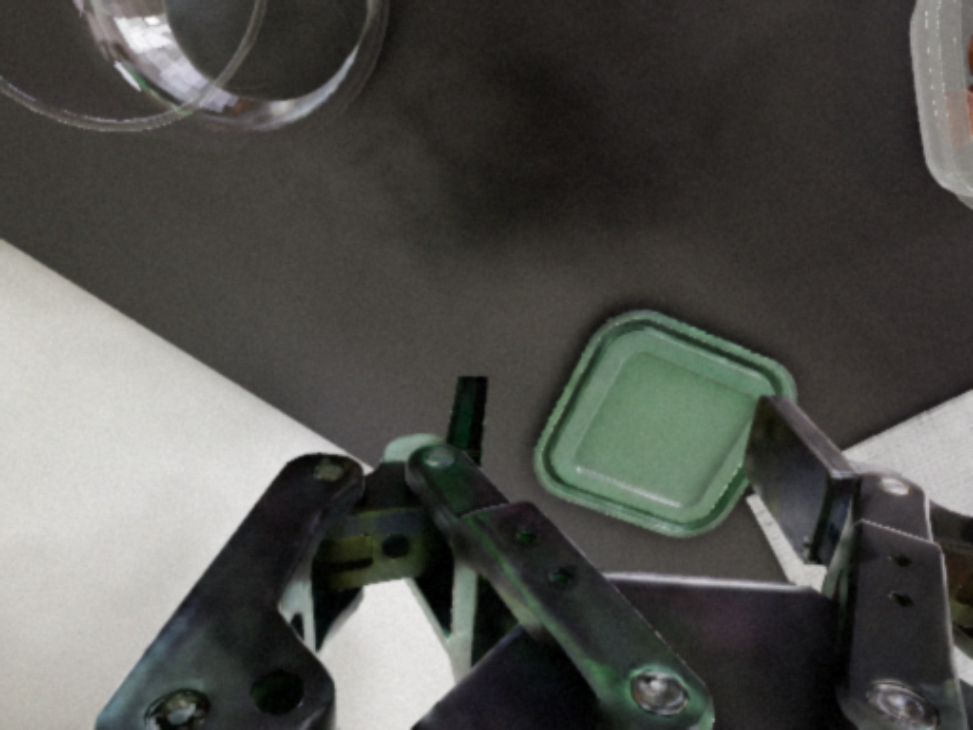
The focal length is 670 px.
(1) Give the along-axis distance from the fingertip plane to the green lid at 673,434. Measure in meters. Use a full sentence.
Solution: In the pointing direction, the distance still to close between the jaws and the green lid at 673,434 is 0.096 meters.
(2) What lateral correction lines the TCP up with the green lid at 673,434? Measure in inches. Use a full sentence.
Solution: The arm's lateral step to align the jaws with the green lid at 673,434 is 1.7 inches right.
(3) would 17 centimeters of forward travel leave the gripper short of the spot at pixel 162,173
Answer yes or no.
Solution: no
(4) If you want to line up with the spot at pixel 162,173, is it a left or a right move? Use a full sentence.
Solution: From the hand's current position, the spot at pixel 162,173 is to the left.
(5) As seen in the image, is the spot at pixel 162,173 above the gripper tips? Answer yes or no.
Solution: Yes.
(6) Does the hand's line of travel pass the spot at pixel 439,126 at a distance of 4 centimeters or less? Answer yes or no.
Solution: no
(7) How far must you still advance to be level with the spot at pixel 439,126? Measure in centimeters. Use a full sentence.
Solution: The gripper's remaining advance to be level with the spot at pixel 439,126 is 9.9 centimeters.
